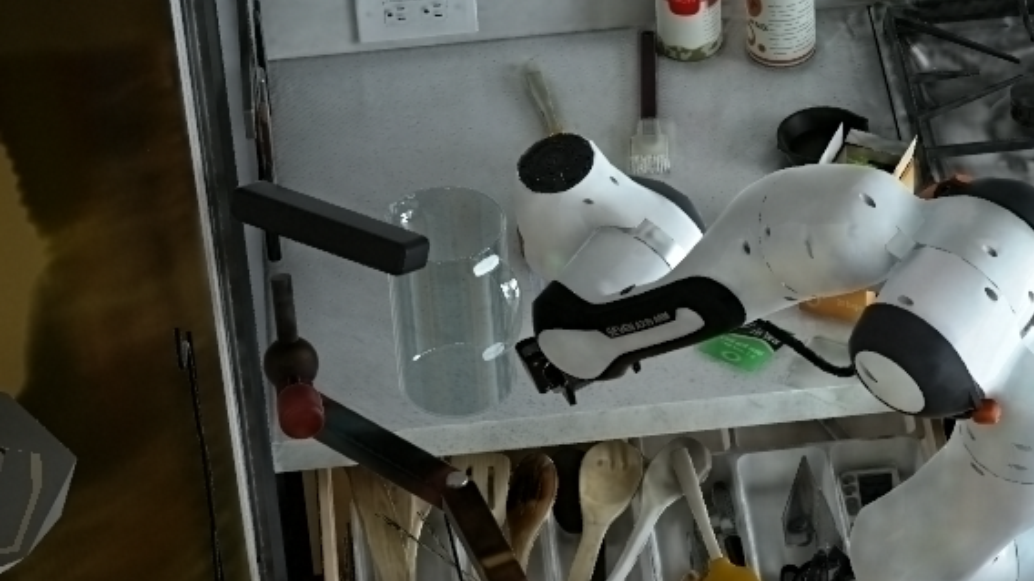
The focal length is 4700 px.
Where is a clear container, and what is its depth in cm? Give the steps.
Location: (470, 330)
Edge pixels: (445, 186), (468, 418)
Size in the image = √((468 - 445)² + (418 - 186)²) = 233 px
Physical size ≈ 22.6 cm
Depth = focal length · physical size / size in the image = 4700 · 22.6 / 233 = 455.9 cm
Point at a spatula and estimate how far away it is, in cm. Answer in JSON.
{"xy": [721, 576], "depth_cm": 450.9}
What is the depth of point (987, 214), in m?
3.78
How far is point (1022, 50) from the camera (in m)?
4.98
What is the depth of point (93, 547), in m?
4.29
